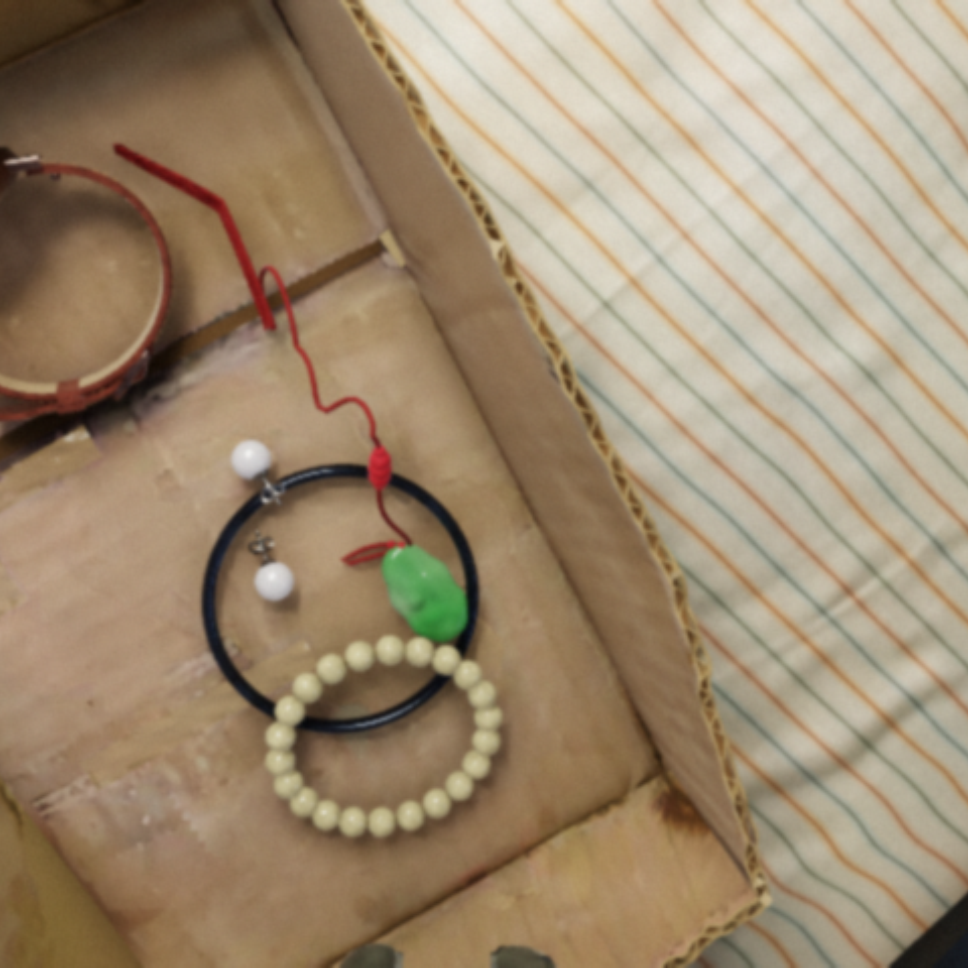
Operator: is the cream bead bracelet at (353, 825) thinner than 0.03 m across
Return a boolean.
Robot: false
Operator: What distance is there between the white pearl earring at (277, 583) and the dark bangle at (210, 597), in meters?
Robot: 0.017 m
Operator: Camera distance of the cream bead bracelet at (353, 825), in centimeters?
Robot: 27.0 cm
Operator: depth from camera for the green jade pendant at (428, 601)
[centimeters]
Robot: 26.7 cm
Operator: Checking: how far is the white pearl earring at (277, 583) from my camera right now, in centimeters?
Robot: 25.6 cm
